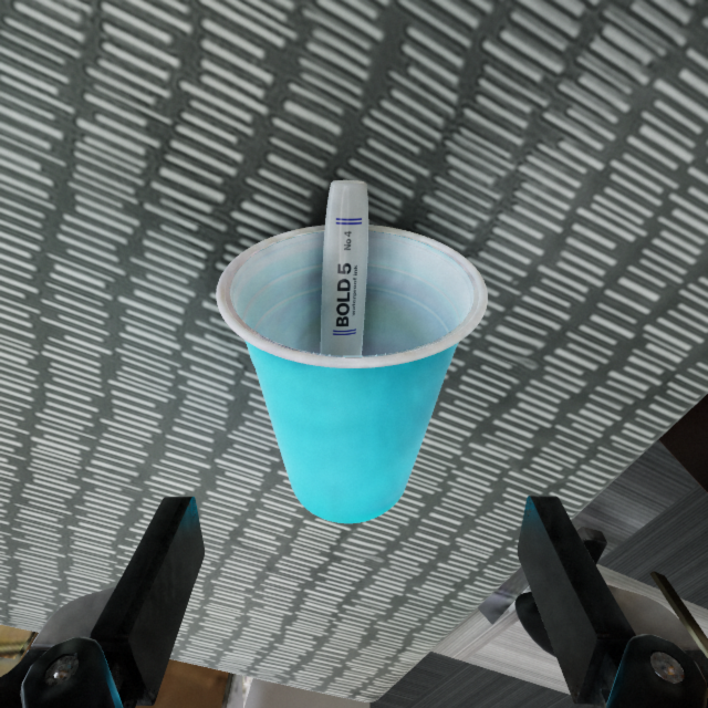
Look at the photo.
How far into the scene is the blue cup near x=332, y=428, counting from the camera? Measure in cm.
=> It's roughly 17 cm from the lens.
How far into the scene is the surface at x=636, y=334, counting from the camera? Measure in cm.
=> It's roughly 24 cm from the lens.
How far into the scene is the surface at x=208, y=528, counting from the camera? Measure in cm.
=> It's roughly 31 cm from the lens.
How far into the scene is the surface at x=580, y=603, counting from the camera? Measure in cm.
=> It's roughly 9 cm from the lens.
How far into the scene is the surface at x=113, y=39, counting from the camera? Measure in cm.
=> It's roughly 17 cm from the lens.
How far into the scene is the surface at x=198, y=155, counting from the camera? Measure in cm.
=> It's roughly 19 cm from the lens.
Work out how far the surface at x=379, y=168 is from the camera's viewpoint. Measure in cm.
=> Looks like 20 cm.
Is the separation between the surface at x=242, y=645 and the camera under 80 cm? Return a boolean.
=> true
